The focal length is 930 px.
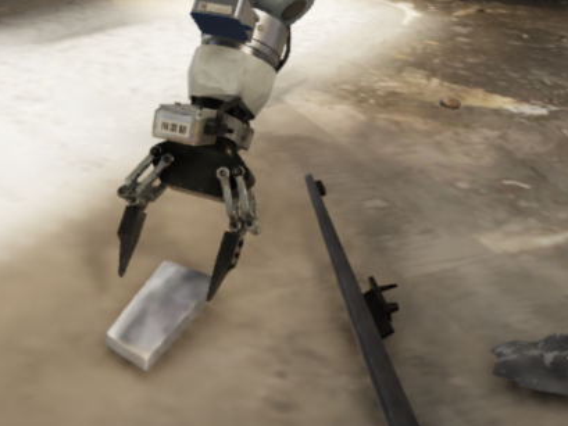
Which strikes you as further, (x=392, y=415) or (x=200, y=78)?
(x=200, y=78)

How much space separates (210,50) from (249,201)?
134 mm

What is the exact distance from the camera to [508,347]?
80.5 cm

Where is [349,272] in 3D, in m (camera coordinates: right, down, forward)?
(0.059, 0.054, 0.846)

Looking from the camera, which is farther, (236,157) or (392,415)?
(236,157)

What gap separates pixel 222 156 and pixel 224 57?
3.29 inches

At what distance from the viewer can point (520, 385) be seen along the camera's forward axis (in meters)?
0.763

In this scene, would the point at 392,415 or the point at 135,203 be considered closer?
the point at 392,415

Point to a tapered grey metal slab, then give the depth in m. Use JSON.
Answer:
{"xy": [175, 304], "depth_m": 0.796}

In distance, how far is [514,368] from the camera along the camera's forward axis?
77.6 cm

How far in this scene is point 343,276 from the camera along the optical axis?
2.766 feet

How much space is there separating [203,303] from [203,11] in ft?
0.826

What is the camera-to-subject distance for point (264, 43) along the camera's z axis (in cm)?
79.6

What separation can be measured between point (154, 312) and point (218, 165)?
13.5cm

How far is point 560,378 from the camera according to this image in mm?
780

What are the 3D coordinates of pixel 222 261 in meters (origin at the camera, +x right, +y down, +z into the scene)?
(-0.051, 0.040, 0.774)

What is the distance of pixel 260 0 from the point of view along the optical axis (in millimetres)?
807

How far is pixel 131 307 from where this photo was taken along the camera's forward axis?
78.6cm
